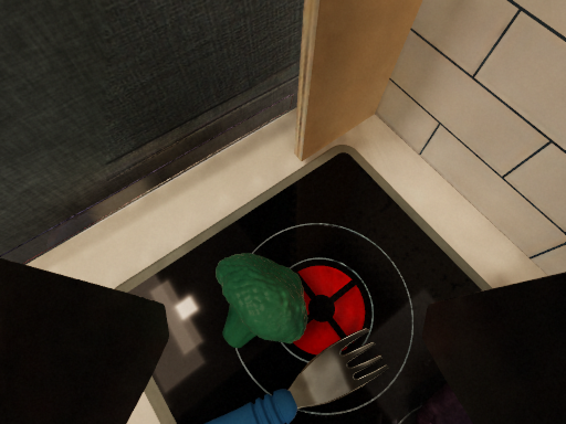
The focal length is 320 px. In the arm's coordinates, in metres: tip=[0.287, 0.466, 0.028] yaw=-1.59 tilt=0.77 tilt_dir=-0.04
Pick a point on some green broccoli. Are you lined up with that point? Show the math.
Green broccoli: pixel (264, 288)
Spot straight below the gripper: (288, 332)
Offset right in the image ≈ -0.011 m
Offset up in the image ≈ 0.019 m
Image right, in the arm's axes = (cos(yaw), sin(yaw)) = (cos(-1.59), sin(-1.59)) = (-0.019, -1.000)
Image up, in the arm's axes = (-sin(yaw), cos(yaw)) = (1.000, -0.019)
Move = offset right × image right + offset up × image up = -0.011 × (-0.019, -1.000) + 0.019 × (1.000, -0.019) = (0.019, 0.011) m
New position = tip + move = (0.287, 0.466) + (0.019, 0.011) = (0.306, 0.477) m
Distance to move = √(0.019² + 0.011²) = 0.022 m
Lined up (within 0.02 m)? 0.022 ≥ 0.02, so no
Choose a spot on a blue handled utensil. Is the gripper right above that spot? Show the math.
Blue handled utensil: pixel (332, 377)
Spot straight below the gripper: (288, 332)
Offset right in the image ≈ 0.024 m
Offset up in the image ≈ -0.021 m
Image right, in the arm's axes = (cos(yaw), sin(yaw)) = (cos(-1.59), sin(-1.59)) = (-0.019, -1.000)
Image up, in the arm's axes = (-sin(yaw), cos(yaw)) = (1.000, -0.019)
Move = offset right × image right + offset up × image up = 0.024 × (-0.019, -1.000) + (-0.021) × (1.000, -0.019) = (-0.021, -0.024) m
New position = tip + move = (0.287, 0.466) + (-0.021, -0.024) = (0.266, 0.442) m
Distance to move = √((-0.021)² + (-0.024)²) = 0.032 m
Lined up (within 0.02 m)? 0.032 ≥ 0.02, so no
